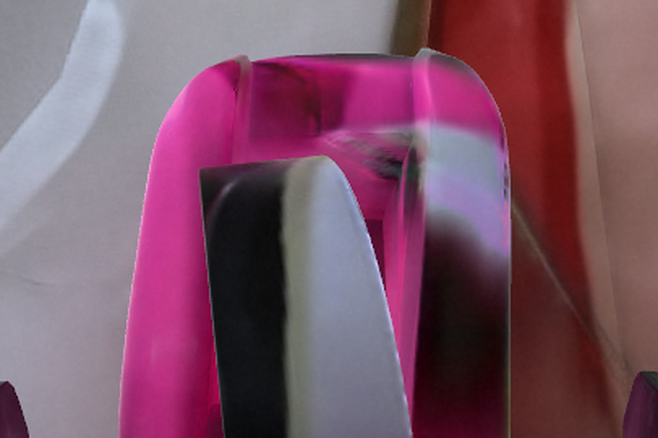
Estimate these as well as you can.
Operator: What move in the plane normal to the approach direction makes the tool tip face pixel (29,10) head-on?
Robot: 0.103 m to the left / 0.039 m up
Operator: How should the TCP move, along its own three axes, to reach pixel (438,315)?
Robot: 0.019 m to the right / 0.013 m up / 0.007 m forward
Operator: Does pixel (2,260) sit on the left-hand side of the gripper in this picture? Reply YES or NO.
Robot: YES
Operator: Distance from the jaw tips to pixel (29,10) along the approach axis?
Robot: 0.152 m
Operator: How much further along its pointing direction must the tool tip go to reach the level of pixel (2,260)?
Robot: 0.093 m
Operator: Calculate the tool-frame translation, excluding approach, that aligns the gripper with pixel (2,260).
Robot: 0.100 m to the left / 0.027 m down
